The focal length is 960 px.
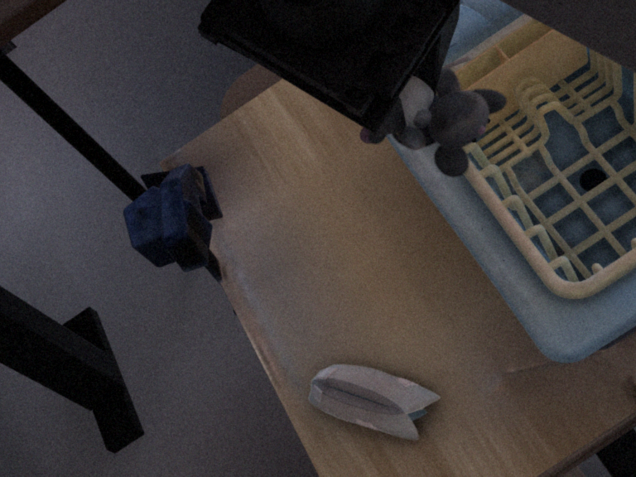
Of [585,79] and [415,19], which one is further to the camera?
[585,79]

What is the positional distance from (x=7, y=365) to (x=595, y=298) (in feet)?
3.42

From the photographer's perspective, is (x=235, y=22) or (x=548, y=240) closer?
(x=235, y=22)

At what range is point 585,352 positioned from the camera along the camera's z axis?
1.709ft

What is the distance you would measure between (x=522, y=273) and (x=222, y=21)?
229mm

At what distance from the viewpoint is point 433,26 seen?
0.43 m

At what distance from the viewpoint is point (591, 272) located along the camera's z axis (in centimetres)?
59.2

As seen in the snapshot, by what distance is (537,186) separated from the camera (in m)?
0.63

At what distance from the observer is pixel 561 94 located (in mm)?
631

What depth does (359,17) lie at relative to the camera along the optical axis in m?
0.41

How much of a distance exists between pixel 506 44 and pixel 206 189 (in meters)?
0.27

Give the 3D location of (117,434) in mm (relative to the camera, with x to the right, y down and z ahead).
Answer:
(-315, 308, 1506)

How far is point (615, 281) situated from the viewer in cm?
52.7

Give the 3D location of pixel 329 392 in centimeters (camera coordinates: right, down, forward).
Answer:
(0.7, 9.8, 61.5)

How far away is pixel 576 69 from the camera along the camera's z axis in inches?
25.07

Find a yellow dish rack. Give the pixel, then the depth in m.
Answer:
[528, 70], 0.621 m

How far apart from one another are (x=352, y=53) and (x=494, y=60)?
8.90 inches

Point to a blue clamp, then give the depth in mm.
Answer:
(162, 228), 674 mm
